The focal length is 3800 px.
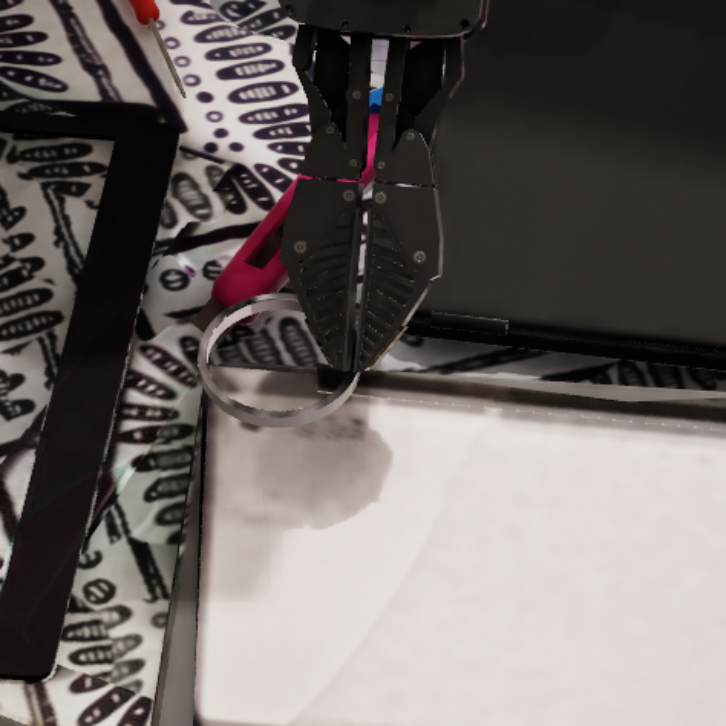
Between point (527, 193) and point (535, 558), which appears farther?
point (527, 193)

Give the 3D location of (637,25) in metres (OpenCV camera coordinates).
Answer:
(0.123, -0.151, 1.708)

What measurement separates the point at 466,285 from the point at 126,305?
14.6 centimetres

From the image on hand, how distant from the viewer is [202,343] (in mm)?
1520

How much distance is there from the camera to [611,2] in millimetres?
1718

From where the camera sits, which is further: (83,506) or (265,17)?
(265,17)

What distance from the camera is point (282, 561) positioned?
59.41 inches

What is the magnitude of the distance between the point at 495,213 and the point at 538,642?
0.228 meters

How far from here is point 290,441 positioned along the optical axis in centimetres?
155.3

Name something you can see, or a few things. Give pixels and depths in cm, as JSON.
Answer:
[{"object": "black screen bezel", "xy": [46, 521], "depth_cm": 153.7}, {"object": "red handled screwdriver", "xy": [146, 11], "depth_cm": 173.7}, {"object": "clear tape roll", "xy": [256, 415], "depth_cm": 149.7}]

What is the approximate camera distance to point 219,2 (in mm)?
1849

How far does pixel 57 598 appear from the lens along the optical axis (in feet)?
4.951

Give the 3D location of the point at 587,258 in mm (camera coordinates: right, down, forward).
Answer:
(95, -44, 1612)

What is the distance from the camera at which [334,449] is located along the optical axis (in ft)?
5.085

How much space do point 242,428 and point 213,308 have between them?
7.3cm

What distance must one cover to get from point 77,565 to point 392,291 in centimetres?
17.0

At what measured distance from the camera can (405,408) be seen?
1.565 metres

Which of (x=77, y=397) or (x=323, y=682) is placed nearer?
(x=323, y=682)
